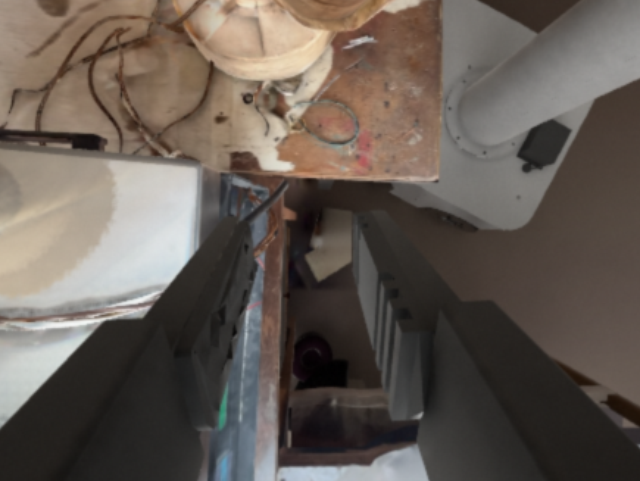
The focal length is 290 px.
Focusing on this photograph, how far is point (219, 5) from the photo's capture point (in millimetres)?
325

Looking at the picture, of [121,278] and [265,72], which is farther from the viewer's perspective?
[265,72]

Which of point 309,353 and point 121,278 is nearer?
point 121,278

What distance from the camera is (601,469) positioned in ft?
0.059

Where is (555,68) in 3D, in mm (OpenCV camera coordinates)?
(416, -306, 504)

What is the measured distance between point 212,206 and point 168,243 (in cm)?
3.9

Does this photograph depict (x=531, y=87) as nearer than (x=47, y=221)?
No

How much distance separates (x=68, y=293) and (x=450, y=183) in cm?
86.6

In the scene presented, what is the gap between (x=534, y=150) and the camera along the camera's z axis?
79.9 cm

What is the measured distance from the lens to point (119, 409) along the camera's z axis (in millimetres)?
24

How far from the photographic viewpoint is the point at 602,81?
472 millimetres

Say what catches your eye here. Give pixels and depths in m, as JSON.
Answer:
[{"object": "dark cable", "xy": [281, 187], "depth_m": 0.279}]

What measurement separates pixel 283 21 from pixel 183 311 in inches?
14.91

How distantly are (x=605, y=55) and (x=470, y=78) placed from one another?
420 millimetres

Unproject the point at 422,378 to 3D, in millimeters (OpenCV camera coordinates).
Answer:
(12, 16, 34)

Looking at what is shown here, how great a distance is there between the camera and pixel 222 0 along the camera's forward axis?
0.315 metres

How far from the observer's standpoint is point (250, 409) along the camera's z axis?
0.328 metres

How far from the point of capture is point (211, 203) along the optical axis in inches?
8.06
